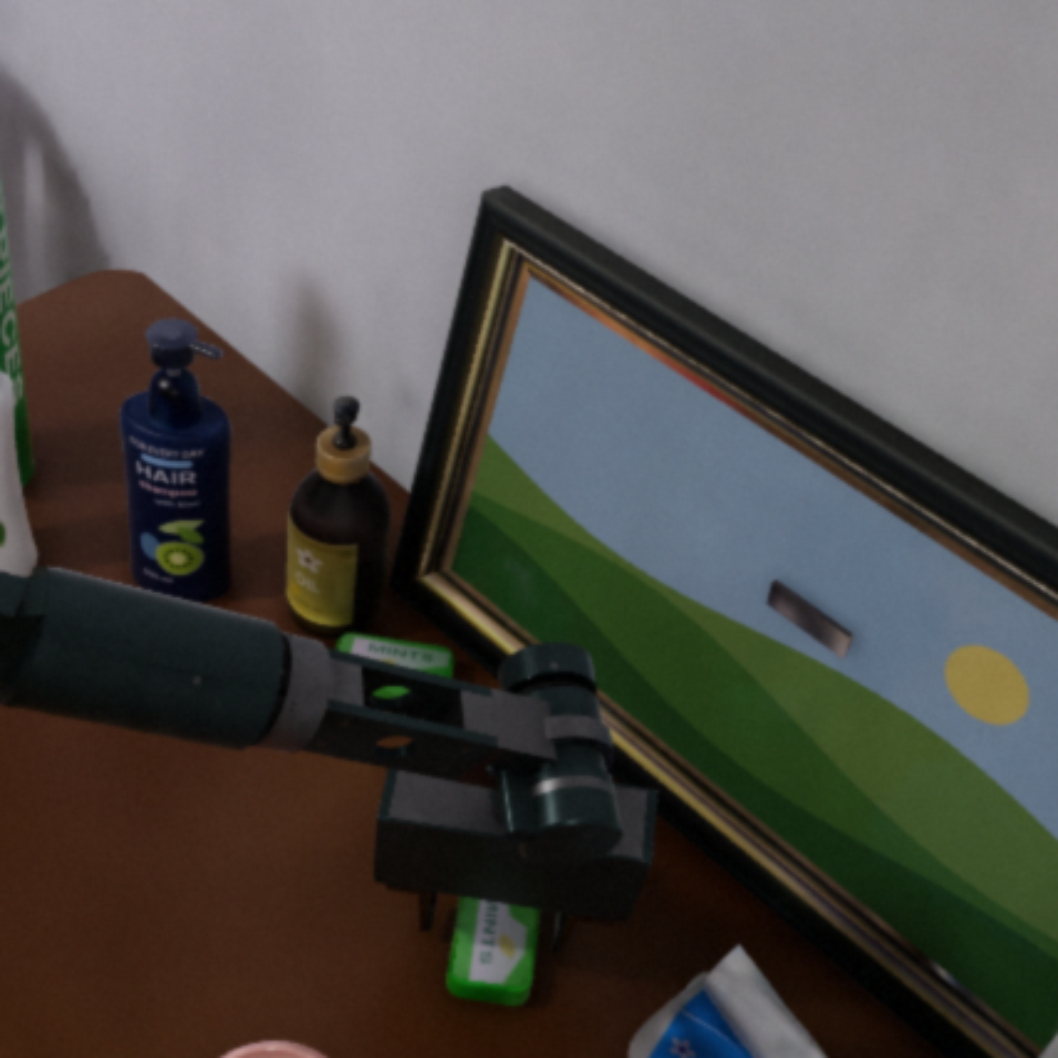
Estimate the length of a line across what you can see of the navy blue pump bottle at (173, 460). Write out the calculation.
Physical size ~ 7.4 cm
Endpoints: (124, 461), (230, 460)
Size in the image = sqrt((230 - 124)**2 + (461 - 460)**2) = 106 px
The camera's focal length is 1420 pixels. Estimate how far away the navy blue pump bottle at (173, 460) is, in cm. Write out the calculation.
Depth = focal length * physical size / size in the image = 1420 * 7.4 / 106 = 99.1 cm
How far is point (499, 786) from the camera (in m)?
0.62
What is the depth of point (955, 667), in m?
0.82
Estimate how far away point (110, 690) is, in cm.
52.1
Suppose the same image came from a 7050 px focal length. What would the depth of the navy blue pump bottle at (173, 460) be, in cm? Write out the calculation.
Depth = focal length * physical size / size in the image = 7050 * 7.4 / 106 = 492.2 cm
